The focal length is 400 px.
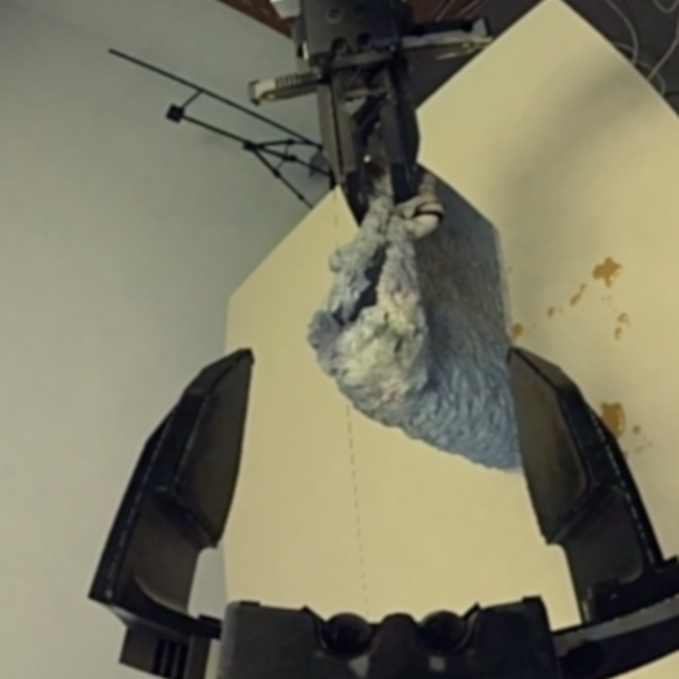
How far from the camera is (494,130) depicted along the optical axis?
0.492 meters

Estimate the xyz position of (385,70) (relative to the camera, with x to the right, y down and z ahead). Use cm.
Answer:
(1.7, -10.7, 13.6)

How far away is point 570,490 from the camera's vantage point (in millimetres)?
69

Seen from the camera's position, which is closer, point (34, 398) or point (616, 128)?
point (616, 128)

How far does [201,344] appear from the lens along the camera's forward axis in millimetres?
1567

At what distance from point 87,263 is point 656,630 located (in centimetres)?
170.4

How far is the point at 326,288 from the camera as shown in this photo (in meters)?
0.789

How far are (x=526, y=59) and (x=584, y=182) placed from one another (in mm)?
254

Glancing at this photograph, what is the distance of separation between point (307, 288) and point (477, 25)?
748 mm

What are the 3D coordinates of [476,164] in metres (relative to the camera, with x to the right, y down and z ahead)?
(0.196, -0.247, 0.514)

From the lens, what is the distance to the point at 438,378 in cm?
12.6

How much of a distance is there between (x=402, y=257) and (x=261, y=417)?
84.4 centimetres

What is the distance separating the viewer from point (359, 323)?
11.3cm

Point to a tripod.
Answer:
[250, 146]

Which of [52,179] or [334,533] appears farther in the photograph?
[52,179]

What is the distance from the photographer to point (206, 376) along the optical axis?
0.300 feet

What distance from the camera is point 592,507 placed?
0.065 m

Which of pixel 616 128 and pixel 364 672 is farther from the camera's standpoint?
pixel 616 128
